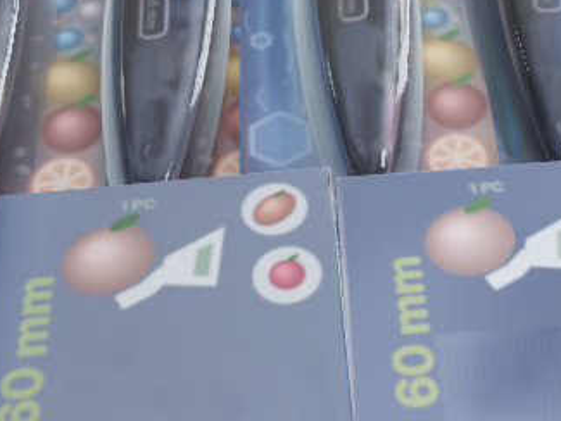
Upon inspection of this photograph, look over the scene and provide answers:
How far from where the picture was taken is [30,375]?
0.229 meters

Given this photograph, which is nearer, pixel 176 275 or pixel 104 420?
pixel 104 420

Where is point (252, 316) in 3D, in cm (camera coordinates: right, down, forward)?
(-0.6, 2.3, 23.2)

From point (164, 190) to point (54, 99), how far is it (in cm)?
8.0

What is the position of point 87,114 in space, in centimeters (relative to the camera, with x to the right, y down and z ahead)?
(-5.6, -2.8, 31.7)

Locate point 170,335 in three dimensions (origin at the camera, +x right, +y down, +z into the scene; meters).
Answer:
(-0.023, 0.027, 0.232)

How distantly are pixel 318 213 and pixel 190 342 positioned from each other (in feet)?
0.142

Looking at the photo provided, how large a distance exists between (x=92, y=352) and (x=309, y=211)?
58 millimetres

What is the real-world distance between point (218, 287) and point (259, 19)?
122 mm

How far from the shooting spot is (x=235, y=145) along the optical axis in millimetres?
309

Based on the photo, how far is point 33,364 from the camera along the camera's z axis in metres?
0.230

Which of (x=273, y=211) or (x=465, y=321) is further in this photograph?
(x=273, y=211)

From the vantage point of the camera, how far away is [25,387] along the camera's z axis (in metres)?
0.227

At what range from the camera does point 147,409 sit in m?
0.221

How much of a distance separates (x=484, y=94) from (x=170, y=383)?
0.138 m

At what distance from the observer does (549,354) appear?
22.0 centimetres

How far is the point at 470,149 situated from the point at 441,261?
2.80 inches

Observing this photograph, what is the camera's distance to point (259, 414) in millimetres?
218

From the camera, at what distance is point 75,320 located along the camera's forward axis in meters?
0.236

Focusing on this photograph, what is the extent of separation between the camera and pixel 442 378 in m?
0.219
